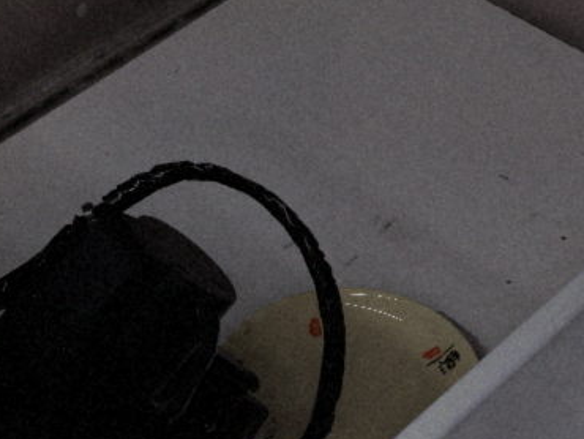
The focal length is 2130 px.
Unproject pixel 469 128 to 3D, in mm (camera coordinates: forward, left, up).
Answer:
(1349, -113, 58)

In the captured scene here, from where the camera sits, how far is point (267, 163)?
52.38 inches

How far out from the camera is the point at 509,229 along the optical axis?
1280 millimetres

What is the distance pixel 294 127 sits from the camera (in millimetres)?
1355

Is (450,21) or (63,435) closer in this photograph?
(63,435)

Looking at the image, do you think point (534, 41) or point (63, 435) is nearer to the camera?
point (63, 435)

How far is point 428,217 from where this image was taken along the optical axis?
4.233 feet

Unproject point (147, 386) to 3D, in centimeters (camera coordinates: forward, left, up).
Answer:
(95.4, 6.4, -7.4)

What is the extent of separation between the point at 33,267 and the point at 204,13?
0.578 metres

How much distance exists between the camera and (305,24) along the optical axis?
4.698 feet

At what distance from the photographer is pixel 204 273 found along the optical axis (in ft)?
3.145

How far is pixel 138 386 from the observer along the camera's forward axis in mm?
951

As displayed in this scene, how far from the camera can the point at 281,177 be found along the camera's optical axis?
1320 mm

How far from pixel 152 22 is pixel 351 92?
0.661 ft

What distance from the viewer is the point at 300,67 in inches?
55.08

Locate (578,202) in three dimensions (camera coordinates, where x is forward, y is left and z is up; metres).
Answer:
(1.295, -0.175, 0.010)

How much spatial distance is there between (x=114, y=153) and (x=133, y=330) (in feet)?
1.355

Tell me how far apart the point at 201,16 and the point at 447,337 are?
405 mm

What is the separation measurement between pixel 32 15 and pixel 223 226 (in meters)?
0.239

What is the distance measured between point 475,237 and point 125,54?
32.8cm
